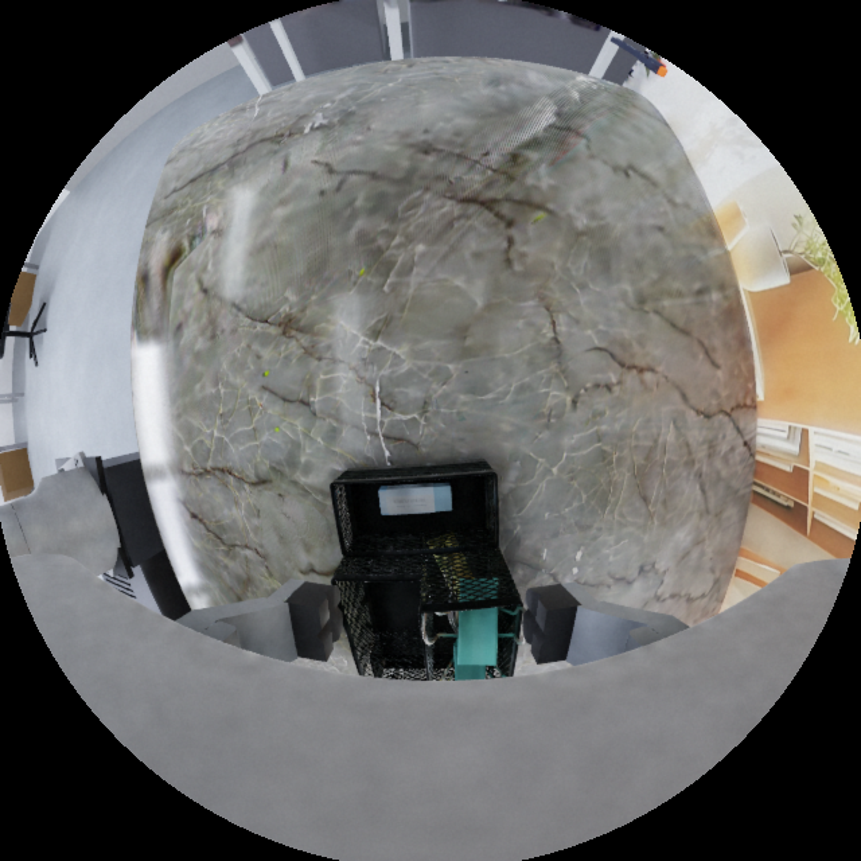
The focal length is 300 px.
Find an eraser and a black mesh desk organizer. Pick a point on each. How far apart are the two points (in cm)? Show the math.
Eraser: pixel (423, 493), depth ≈ 20.4 cm
Black mesh desk organizer: pixel (401, 589), depth ≈ 22.4 cm
Gap in the image plane ≈ 9.0 cm
Depth gap = 22.4 - 20.4 = 2.0 cm
Total distance = √(gap in the image plane² + depth gap²) = √(9.0² + 2.0²) = 9.2 cm
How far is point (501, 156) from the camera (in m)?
0.185
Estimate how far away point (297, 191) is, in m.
0.190
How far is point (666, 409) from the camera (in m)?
0.209
